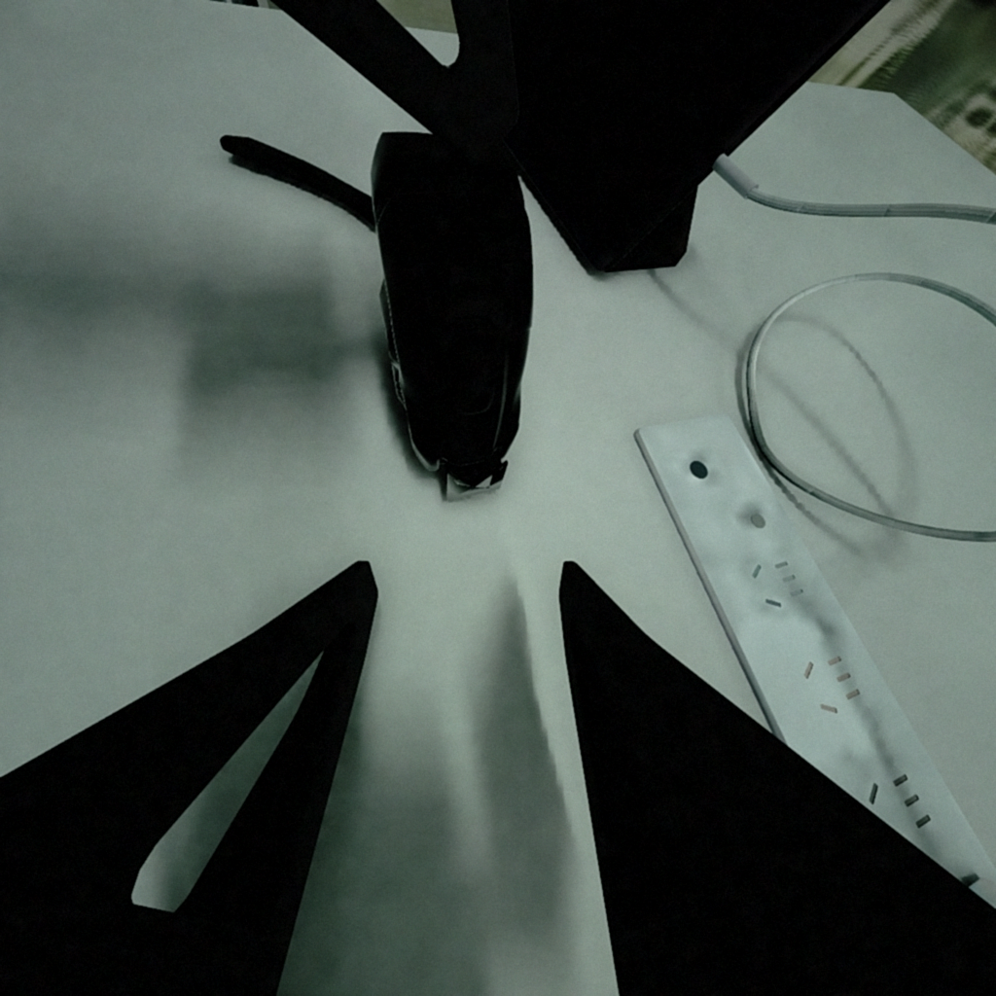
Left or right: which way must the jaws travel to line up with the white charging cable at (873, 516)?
Confirmed: right.
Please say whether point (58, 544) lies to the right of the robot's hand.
No.
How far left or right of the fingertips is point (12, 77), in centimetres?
About 28.4 centimetres to the left.
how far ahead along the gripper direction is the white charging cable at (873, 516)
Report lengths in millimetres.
Roughly 52 millimetres ahead of the tips.
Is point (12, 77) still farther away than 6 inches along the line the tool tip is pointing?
Yes.
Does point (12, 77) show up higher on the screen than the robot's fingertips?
Yes.
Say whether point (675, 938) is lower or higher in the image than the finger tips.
In the image, point (675, 938) appears lower than the finger tips.
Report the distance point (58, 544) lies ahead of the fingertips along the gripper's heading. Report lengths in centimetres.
2.1 centimetres more.
